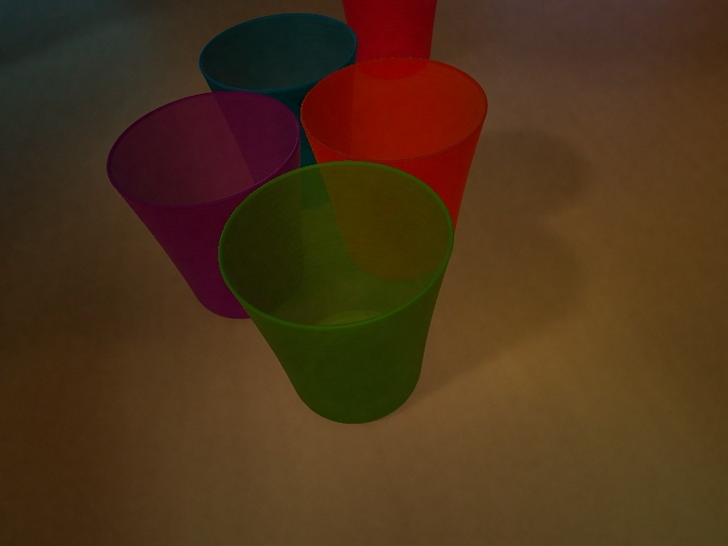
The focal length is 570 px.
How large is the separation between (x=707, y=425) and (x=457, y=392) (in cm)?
9.3

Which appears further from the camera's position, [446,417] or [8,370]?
[8,370]

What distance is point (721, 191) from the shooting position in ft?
0.964

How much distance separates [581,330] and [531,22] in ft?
0.950

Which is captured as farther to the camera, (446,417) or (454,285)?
(454,285)

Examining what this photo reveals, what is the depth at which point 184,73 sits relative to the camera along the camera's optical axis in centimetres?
42.1

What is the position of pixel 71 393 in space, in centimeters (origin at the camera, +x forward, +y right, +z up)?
(24.2, -12.5, -5.2)

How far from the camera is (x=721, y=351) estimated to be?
23.1 cm

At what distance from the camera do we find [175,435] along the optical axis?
0.225m

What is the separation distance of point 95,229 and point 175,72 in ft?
0.553

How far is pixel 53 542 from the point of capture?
0.659 ft

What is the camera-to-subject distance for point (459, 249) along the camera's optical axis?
0.920 feet

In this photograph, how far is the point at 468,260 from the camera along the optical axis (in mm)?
275

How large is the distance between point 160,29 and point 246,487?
0.408 m

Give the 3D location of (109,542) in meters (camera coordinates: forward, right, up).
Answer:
(0.199, -0.090, -0.095)

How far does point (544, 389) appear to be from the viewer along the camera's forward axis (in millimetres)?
226
